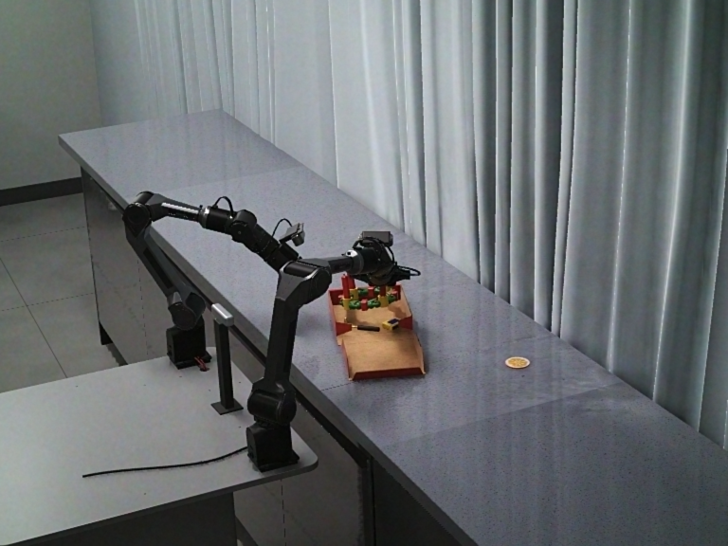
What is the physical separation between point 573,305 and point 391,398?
20.21 inches

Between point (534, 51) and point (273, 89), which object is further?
point (273, 89)

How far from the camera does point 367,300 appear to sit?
11.594 feet

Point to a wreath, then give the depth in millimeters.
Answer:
[391,298], 3554 millimeters

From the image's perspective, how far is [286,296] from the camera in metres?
3.071

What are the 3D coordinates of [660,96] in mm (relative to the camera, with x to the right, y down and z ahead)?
(613, -366, 3000)

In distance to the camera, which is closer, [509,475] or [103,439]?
[509,475]

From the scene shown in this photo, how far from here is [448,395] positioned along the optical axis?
3205 millimetres

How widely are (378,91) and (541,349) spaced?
3.506 feet

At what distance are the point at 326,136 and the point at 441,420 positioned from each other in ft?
5.458

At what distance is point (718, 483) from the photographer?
9.253 ft

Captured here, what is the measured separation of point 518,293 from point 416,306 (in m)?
0.257

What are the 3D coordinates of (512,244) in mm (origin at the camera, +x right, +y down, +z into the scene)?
(368, -72, 3594)

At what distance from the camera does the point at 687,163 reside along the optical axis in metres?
2.888

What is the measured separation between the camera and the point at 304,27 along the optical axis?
454.4cm

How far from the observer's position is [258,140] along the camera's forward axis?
5.026 metres

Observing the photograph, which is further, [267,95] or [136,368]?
[267,95]

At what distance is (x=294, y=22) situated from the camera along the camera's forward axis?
460.9cm
